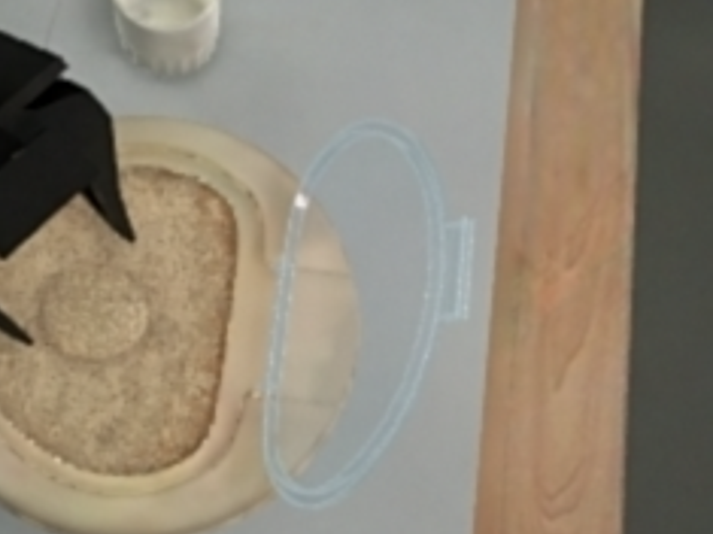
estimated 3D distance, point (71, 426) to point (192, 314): 8 cm
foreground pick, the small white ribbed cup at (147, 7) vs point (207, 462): Point (207, 462)
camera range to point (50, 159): 34 cm
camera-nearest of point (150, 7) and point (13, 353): Point (13, 353)
